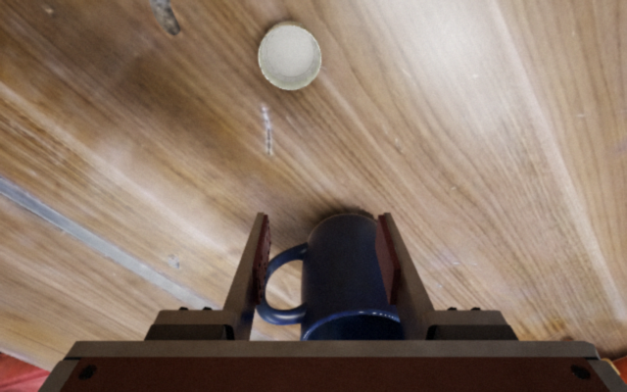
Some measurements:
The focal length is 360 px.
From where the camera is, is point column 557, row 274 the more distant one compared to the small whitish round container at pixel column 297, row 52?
yes
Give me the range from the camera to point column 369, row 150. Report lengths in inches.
Point column 369, row 150 sits about 10.8 in away.
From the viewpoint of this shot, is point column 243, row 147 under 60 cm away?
yes
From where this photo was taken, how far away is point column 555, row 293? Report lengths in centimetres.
Around 38.1 cm.
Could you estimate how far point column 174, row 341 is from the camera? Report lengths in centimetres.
Roughly 10.4 cm.
